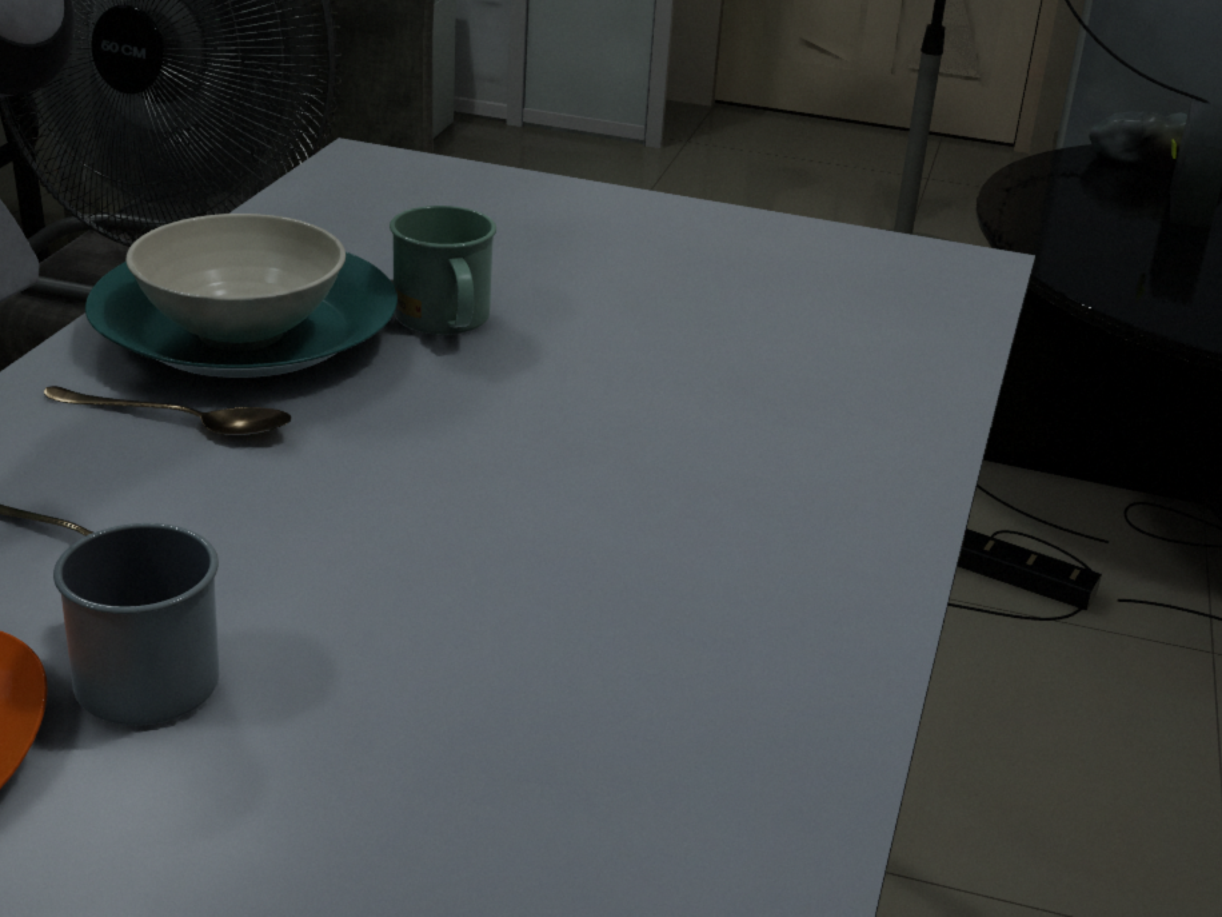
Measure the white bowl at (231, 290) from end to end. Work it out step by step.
True size ≈ 14.8 cm
Edge pixels: (137, 282), (334, 282)
Apparent size = 334 - 137 = 197 px
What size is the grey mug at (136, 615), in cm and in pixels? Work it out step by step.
True size ≈ 11.6 cm
Edge pixels: (136, 523), (136, 726)
Apparent size = 726 - 523 = 203 px
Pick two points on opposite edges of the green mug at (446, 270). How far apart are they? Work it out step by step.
True size ≈ 8.1 cm
Edge pixels: (393, 270), (492, 270)
Apparent size = 492 - 393 = 99 px
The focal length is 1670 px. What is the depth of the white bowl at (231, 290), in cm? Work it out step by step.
Depth = focal length · true size / apparent size = 1670 · 14.8 / 197 = 125.5 cm
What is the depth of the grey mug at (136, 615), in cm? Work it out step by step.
Depth = focal length · true size / apparent size = 1670 · 11.6 / 203 = 95.4 cm
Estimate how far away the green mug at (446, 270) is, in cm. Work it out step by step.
Depth = focal length · true size / apparent size = 1670 · 8.1 / 99 = 136.6 cm
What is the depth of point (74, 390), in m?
1.269
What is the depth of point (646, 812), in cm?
90.0
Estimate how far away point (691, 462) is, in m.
1.232
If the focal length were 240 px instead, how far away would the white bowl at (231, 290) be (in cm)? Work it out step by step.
Depth = focal length · true size / apparent size = 240 · 14.8 / 197 = 18.0 cm
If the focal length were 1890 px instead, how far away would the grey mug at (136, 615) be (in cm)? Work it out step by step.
Depth = focal length · true size / apparent size = 1890 · 11.6 / 203 = 108.0 cm
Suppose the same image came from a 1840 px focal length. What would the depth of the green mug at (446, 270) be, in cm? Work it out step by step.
Depth = focal length · true size / apparent size = 1840 · 8.1 / 99 = 150.5 cm
